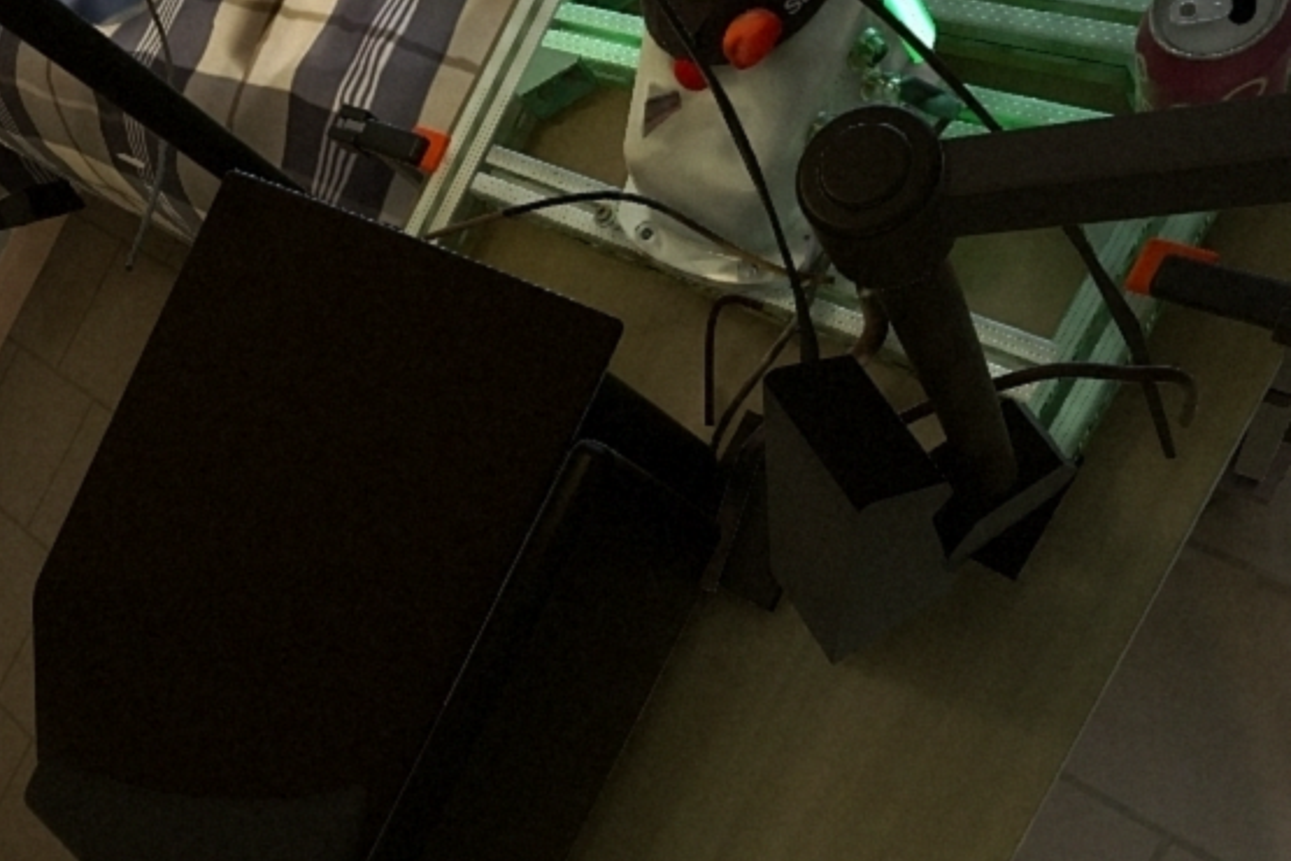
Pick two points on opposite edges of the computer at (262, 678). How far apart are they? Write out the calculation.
True size ≈ 37.1 cm
Edge pixels: (39, 574), (583, 828)
Size in the image = √((583 − 39)² + (828 − 574)²) = 600 px
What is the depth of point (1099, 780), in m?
1.289
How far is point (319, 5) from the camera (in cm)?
107.9
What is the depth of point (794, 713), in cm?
66.3
